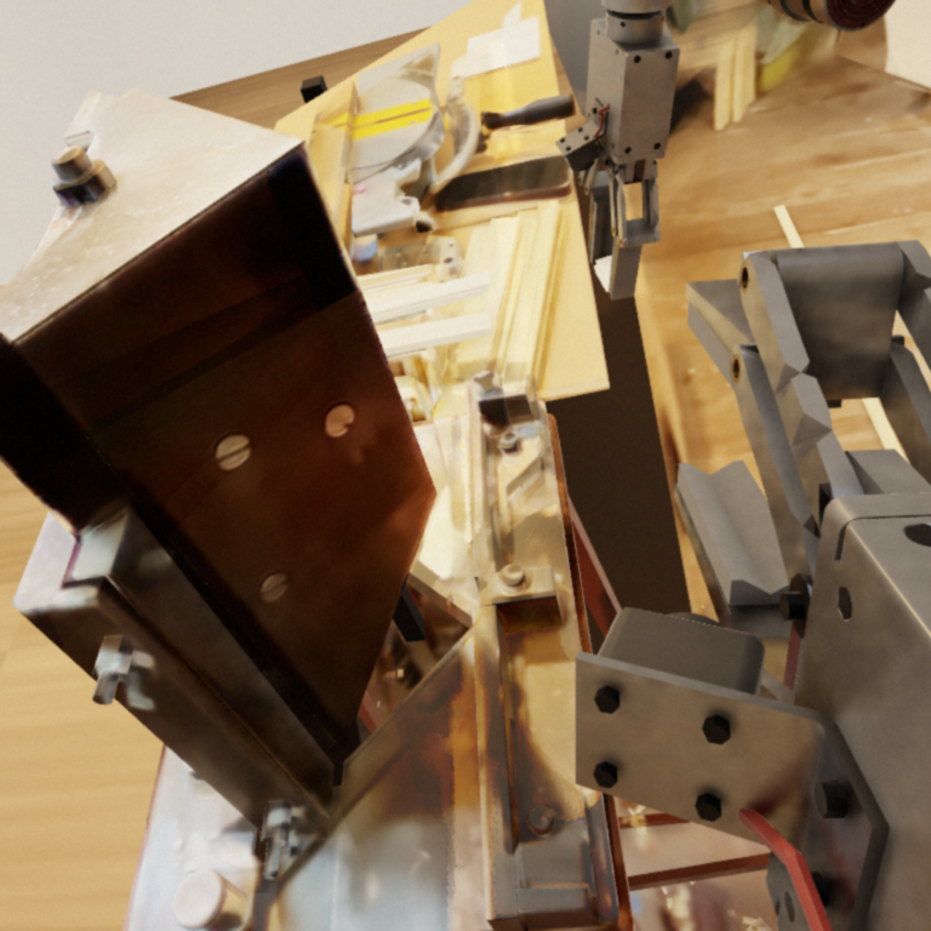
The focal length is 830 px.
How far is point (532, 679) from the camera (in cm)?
45.4
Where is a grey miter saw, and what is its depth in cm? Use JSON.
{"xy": [361, 148], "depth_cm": 104.2}
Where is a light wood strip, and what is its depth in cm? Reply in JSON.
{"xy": [418, 301], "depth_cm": 76.1}
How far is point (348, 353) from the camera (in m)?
0.320
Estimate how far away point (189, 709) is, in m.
0.319
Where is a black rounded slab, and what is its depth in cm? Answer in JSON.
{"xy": [468, 195], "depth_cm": 103.1}
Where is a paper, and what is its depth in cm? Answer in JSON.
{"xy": [501, 55], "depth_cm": 131.9}
